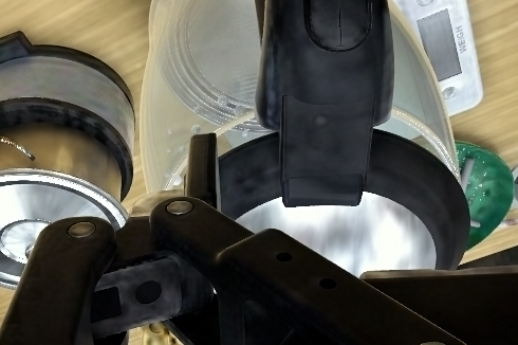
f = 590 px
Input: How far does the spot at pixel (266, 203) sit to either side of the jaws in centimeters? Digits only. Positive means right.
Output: -2.4
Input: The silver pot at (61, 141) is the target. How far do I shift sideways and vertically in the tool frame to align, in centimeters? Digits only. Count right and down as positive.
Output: [-14.2, 8.2]
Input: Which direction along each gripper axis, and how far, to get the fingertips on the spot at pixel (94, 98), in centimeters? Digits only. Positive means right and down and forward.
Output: [-12.8, 6.8, 22.5]
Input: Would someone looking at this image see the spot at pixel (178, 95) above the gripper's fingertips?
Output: yes
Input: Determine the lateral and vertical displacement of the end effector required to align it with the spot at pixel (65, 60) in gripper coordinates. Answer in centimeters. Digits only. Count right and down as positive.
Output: [-15.2, 4.8]
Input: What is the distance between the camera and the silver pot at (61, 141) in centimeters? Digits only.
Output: 37.5
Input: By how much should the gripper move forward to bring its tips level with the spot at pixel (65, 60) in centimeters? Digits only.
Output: 24.8
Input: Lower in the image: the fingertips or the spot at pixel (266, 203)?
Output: the spot at pixel (266, 203)
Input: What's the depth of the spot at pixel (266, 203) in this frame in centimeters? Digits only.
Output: 20.7
